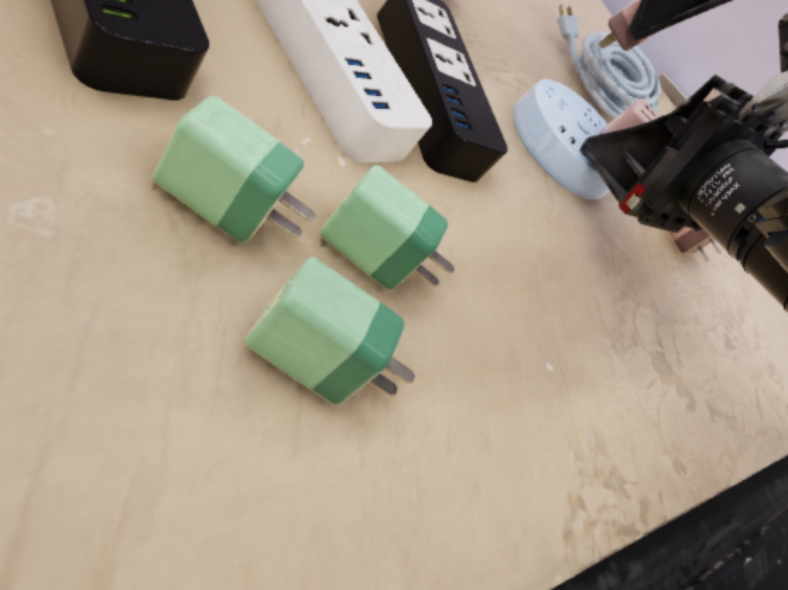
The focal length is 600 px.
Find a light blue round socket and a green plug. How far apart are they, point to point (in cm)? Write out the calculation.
Light blue round socket: at (558, 107), depth ~ 49.5 cm
Green plug: at (372, 242), depth ~ 27.7 cm
Difference across the image ~ 16.9 cm
Depth difference = 49.5 - 27.7 = 21.8 cm
Total distance = sqrt(difference across the image**2 + depth difference**2) = sqrt(16.9**2 + 21.8**2) = 27.6 cm
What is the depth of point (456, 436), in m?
0.272
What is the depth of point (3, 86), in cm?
23.1
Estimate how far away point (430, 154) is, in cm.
37.7
